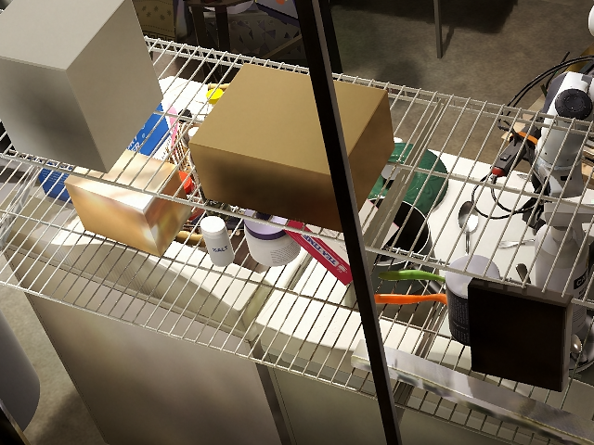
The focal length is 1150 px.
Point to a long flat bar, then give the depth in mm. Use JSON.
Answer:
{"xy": [515, 412], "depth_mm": 1720}

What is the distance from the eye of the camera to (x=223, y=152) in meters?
1.51

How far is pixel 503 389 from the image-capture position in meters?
1.75

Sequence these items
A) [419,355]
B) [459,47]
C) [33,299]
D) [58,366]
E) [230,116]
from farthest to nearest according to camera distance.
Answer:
[459,47] > [58,366] > [33,299] > [419,355] > [230,116]

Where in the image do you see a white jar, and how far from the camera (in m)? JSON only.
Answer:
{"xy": [267, 257], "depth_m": 2.002}

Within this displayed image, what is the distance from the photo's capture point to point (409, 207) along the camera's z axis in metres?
2.35

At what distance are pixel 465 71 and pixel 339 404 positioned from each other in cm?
205.7

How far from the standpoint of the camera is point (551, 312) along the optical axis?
1.41 m

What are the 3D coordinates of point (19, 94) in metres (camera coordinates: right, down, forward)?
(-0.391, -0.181, 1.622)

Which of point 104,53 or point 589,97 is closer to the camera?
point 104,53

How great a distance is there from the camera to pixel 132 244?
2.10 meters

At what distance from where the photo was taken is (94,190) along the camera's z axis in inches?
80.02

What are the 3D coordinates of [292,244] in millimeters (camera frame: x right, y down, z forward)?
(-7, 38, 2000)

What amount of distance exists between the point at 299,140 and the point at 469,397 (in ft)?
1.70

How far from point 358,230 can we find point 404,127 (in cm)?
254.2

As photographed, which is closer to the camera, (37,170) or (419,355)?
(419,355)

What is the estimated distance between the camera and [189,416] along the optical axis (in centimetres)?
278.9

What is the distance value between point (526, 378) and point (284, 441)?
1.18m

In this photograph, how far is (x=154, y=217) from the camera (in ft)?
6.64
